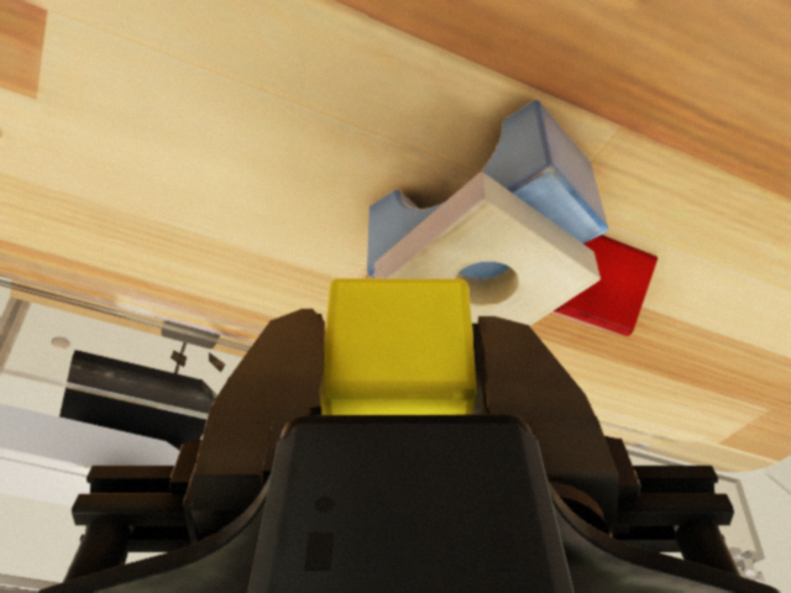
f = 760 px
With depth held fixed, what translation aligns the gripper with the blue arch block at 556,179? Right by 39mm / up by 20mm
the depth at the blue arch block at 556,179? 186mm
